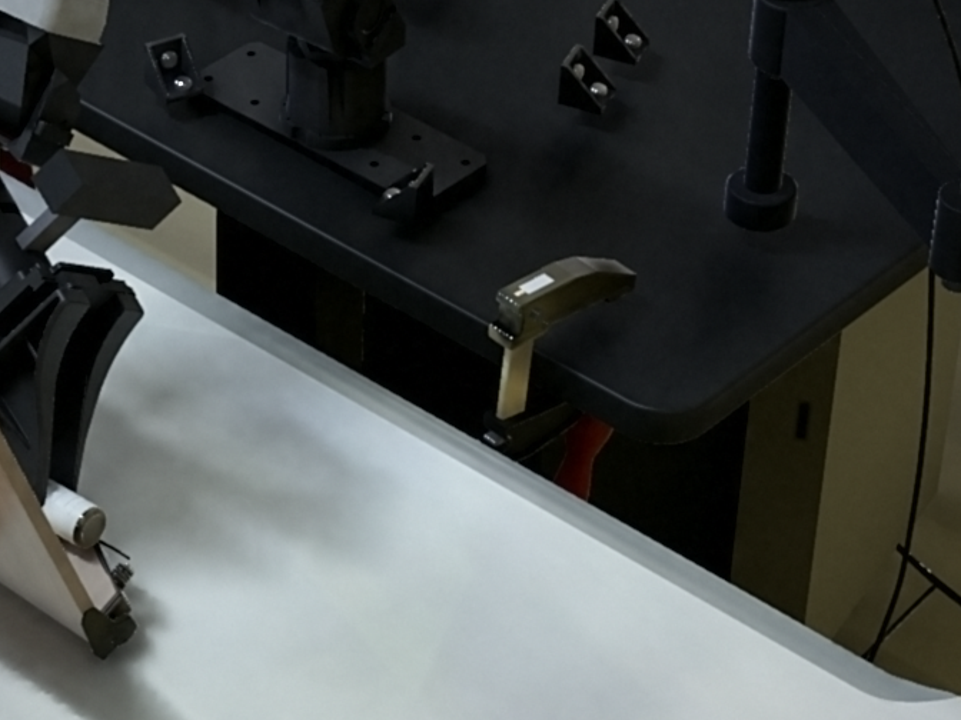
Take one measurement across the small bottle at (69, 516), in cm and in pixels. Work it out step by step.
True size ~ 3.5 cm
Edges: (45, 502), (102, 535)
Size in pixels = sqrt((102 - 45)**2 + (535 - 502)**2) = 66 px
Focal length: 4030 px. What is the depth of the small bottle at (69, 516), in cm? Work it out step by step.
Distance = focal length * true size / size in pixels = 4030 * 3.5 / 66 = 213.7 cm
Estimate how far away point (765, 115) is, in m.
2.399
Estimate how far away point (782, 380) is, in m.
3.088
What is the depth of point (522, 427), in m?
2.398
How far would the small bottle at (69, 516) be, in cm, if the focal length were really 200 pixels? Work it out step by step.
Distance = focal length * true size / size in pixels = 200 * 3.5 / 66 = 10.6 cm
